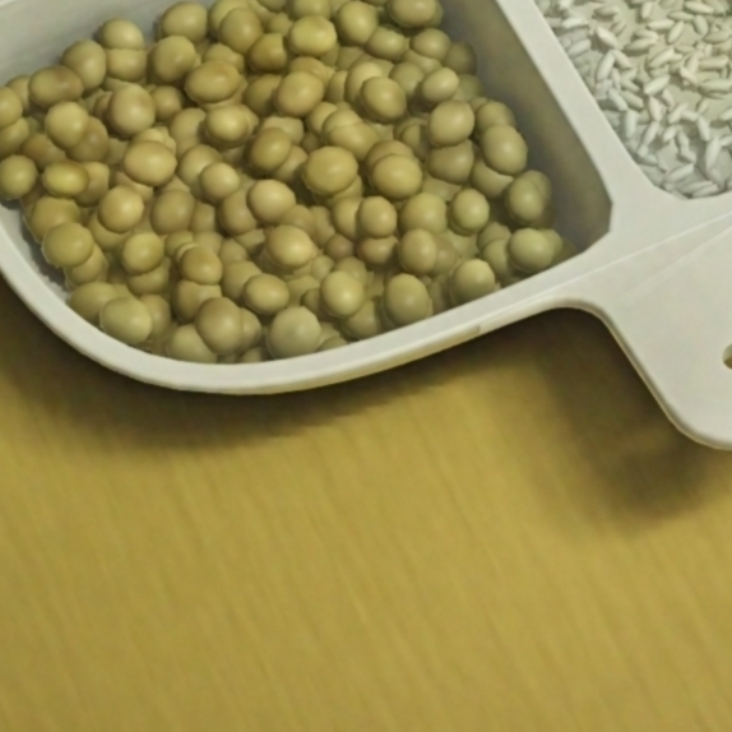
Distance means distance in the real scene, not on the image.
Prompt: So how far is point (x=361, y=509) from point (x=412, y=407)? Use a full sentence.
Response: The estimated distance from point (x=412, y=407) to point (x=361, y=509) is 0.7in.

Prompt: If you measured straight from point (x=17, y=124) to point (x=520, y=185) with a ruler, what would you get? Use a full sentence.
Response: Taking depth into account, point (x=17, y=124) and point (x=520, y=185) are 2.8in apart.

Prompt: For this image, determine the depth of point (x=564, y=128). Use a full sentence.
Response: From the lens, point (x=564, y=128) is about 16.5in away.

